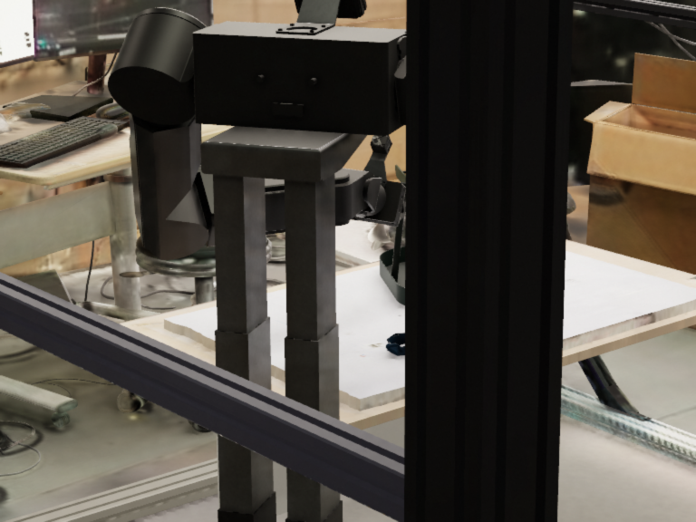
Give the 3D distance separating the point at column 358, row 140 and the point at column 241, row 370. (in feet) 1.1
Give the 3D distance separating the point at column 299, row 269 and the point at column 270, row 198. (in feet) 1.6
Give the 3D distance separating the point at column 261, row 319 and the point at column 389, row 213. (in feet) 2.0
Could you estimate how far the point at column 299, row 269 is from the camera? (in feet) 7.2
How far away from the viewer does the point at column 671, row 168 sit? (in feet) 15.5
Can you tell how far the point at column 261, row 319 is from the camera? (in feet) 7.5
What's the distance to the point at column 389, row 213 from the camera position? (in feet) 9.3
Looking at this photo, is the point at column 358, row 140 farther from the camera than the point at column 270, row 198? no
